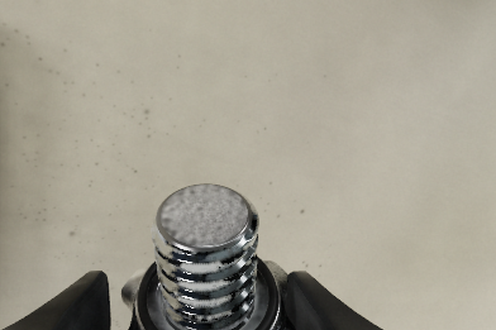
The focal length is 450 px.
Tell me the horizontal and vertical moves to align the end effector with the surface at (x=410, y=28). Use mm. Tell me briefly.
141 mm right and 87 mm up, then it's aligned.
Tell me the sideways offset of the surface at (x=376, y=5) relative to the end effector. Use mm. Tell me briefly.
About 110 mm right.
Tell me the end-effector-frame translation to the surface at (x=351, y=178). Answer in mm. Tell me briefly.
Move 112 mm right, 22 mm down and 211 mm forward.
